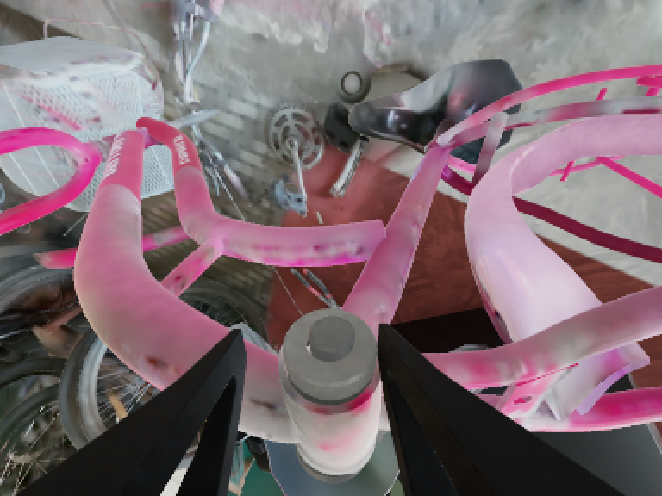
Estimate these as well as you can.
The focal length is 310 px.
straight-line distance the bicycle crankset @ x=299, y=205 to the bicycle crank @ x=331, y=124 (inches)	7.8
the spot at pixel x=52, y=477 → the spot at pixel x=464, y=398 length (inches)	2.8
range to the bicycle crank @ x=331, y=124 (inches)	24.9
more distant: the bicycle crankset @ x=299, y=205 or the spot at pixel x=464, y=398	bicycle crankset @ x=299, y=205
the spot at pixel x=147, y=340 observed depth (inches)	5.6
